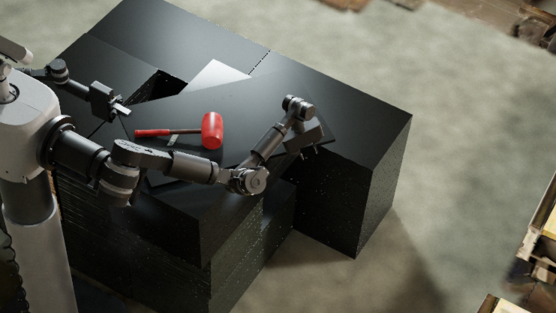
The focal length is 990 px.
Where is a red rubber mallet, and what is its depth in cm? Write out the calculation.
Location: (207, 131)
Edge pixels: (135, 130), (222, 130)
Apparent size = 222 - 135 = 87 px
Actual size: about 30.9 cm
Distance = focal length * actual size / apparent size = 990 * 30.9 / 87 = 351.6 cm
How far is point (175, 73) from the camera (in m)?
4.135
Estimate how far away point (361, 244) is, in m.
4.416
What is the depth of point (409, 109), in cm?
504.1
